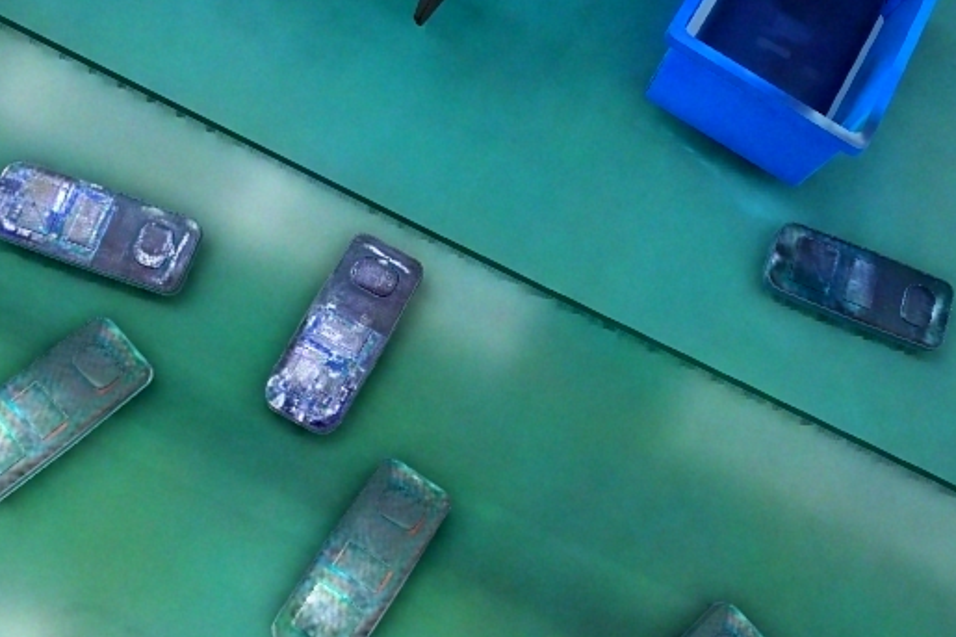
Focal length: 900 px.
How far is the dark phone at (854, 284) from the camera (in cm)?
54.8
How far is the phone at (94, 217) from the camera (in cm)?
51.7
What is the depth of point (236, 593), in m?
0.485
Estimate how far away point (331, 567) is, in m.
0.482
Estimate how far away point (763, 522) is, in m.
0.527
